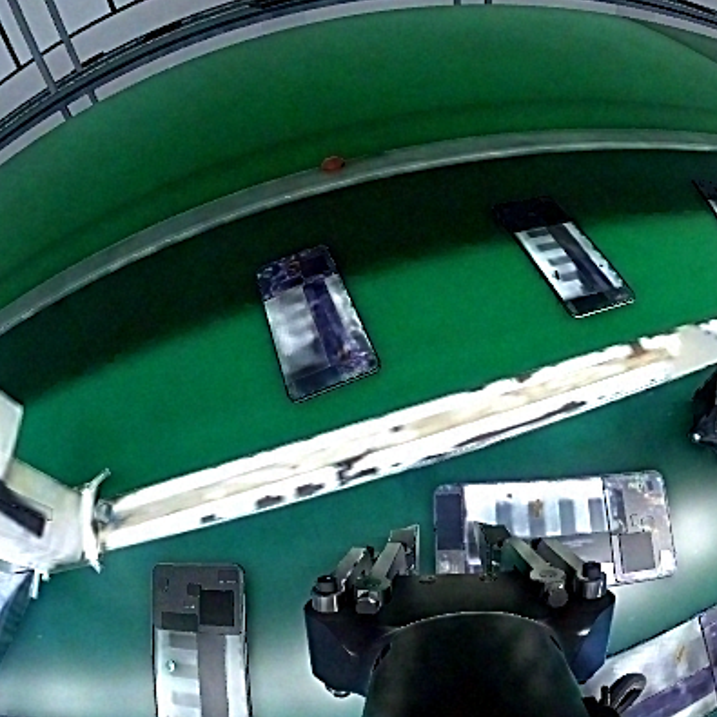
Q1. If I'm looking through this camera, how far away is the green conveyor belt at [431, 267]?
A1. 379 mm

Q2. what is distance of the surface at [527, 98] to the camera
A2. 572 mm

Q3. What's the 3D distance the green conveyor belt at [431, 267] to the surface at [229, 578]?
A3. 301 mm

